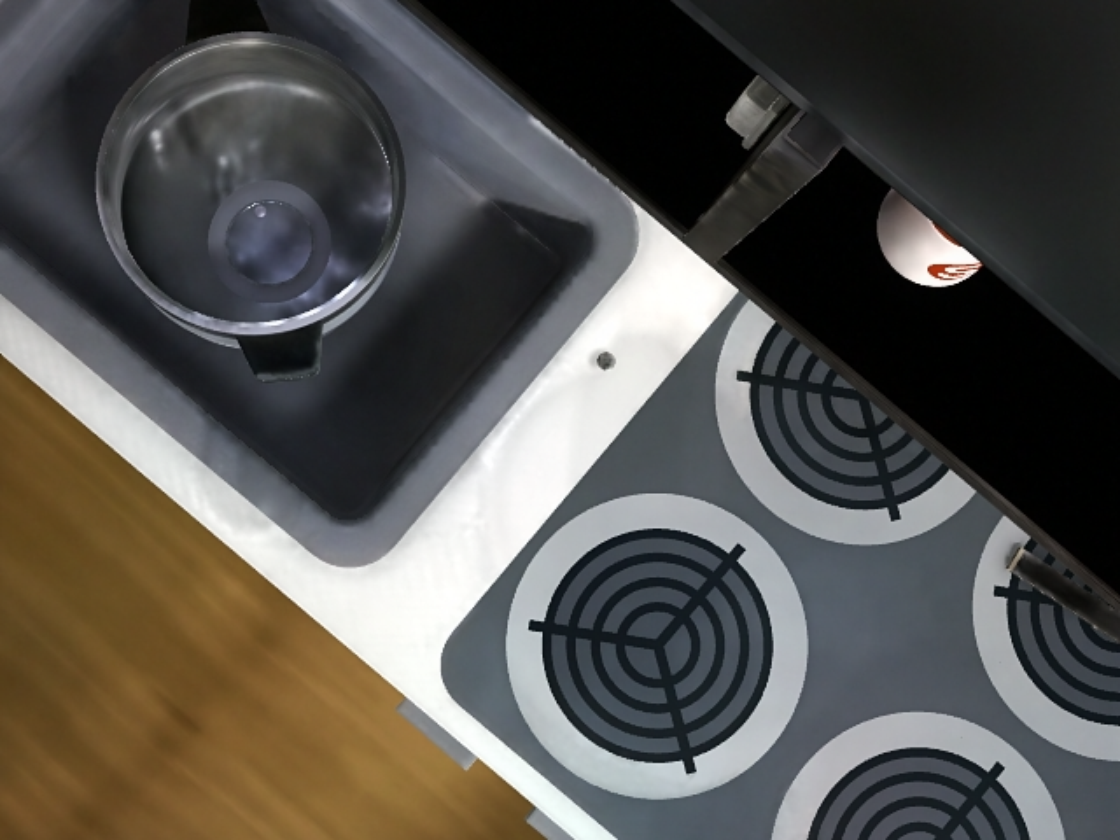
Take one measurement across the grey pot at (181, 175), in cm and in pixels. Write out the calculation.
Actual span ≈ 12.6 cm
Opposite edges: (122, 96), (382, 279)
Span in pixels = √((382 - 122)² + (279 - 96)²) = 318 px
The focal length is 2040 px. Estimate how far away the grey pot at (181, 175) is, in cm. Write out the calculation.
Distance = focal length · actual span / span in pixels = 2040 · 12.6 / 318 = 80.8 cm
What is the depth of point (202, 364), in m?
0.856
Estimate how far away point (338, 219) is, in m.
0.865
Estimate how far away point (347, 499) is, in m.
0.856
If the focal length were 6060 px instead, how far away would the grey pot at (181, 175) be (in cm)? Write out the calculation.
Distance = focal length · actual span / span in pixels = 6060 · 12.6 / 318 = 240.1 cm
